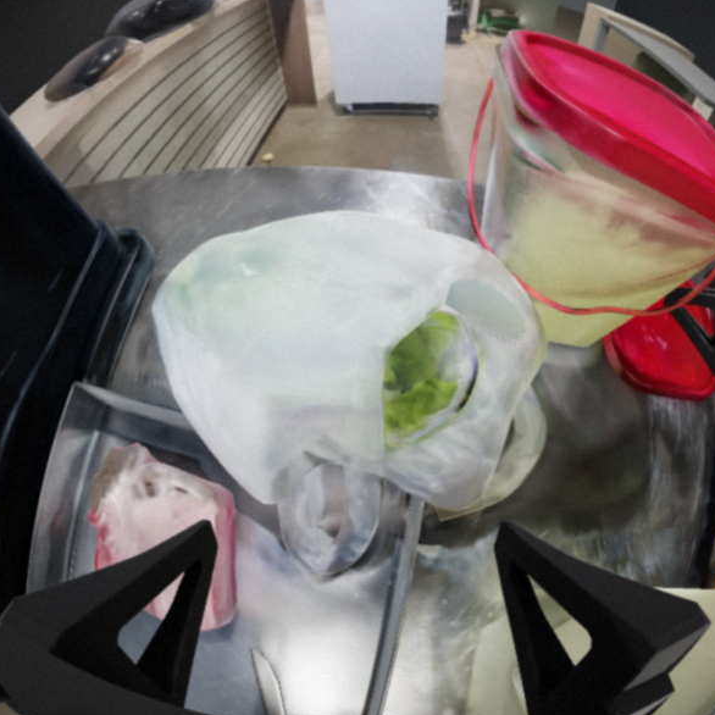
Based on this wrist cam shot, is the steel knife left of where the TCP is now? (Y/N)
Y

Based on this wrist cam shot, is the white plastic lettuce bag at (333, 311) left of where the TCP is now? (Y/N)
Y

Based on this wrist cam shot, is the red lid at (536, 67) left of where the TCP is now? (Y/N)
N

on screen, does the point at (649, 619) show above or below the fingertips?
below

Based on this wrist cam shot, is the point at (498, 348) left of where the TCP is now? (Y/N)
N

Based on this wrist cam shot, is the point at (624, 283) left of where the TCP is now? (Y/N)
N

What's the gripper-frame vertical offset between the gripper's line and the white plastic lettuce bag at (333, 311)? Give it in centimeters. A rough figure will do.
up by 6cm

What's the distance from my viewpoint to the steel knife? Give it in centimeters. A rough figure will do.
20cm

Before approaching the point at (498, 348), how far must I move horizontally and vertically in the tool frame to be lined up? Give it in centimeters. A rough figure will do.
right by 9cm and up by 3cm

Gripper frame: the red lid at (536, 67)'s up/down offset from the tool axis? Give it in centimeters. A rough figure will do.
up by 19cm

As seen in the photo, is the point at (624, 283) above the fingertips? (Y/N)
Y

